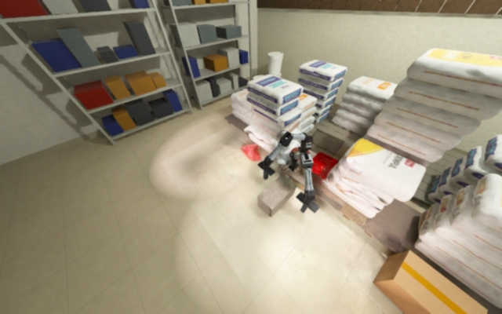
how wide is the grey rectangular stool, more than 0.2 m?
A) No B) Yes
B
Can you tell how far the grey rectangular stool is from the camera?
A) 1.44 m B) 3.00 m
A
How much length does the grey rectangular stool have?
A) 0.42 m B) 0.72 m C) 1.25 m
A
I'm wondering how far the white sack at (x=275, y=122) is from the sack at (x=267, y=88).
A) 0.20 m B) 0.35 m C) 0.63 m
B
What's the depth to the sack at (x=267, y=88)?
A) 1.54 m B) 0.90 m
A
